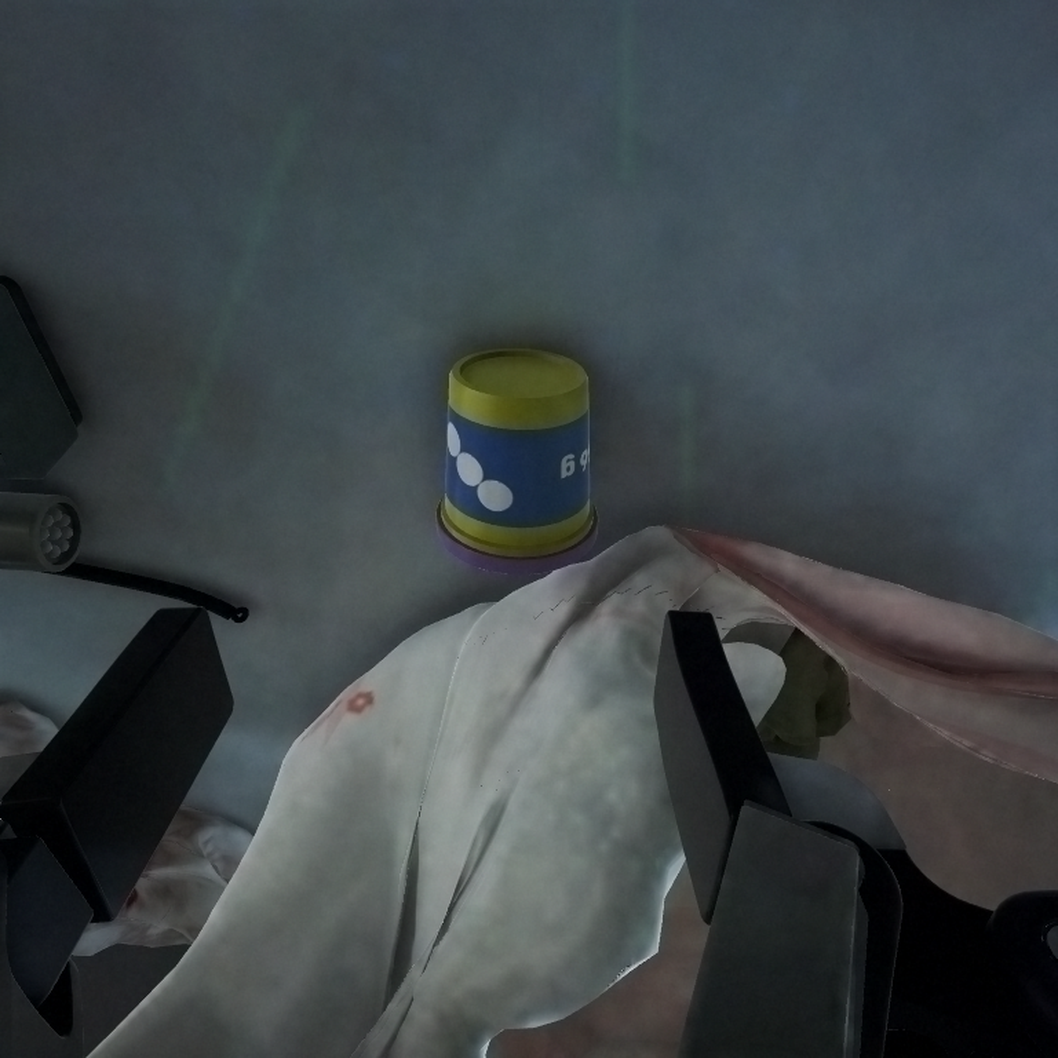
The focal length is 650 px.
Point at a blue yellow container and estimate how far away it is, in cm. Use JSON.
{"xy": [537, 404], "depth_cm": 16.2}
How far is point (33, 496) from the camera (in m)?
0.220
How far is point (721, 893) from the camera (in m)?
0.051
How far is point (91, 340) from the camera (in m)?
0.189
